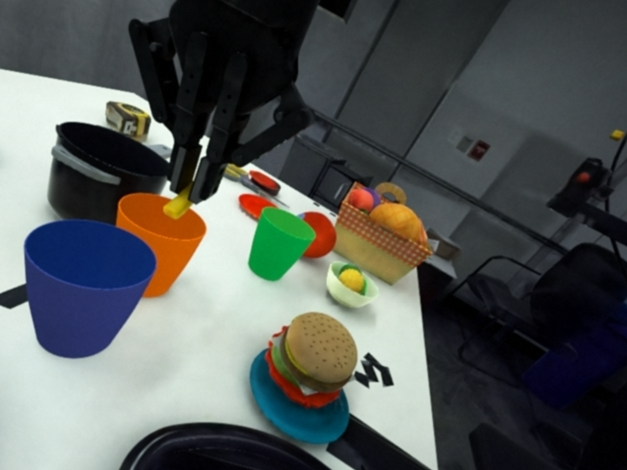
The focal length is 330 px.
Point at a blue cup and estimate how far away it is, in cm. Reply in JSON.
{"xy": [72, 263], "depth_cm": 25.6}
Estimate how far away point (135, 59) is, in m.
1.429
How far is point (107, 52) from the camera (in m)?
1.271
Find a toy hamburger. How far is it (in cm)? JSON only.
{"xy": [322, 357], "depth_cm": 27.0}
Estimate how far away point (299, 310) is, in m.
0.428
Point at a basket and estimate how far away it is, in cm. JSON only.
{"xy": [379, 254], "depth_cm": 61.3}
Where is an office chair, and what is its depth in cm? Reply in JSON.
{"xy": [570, 281], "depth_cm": 149.6}
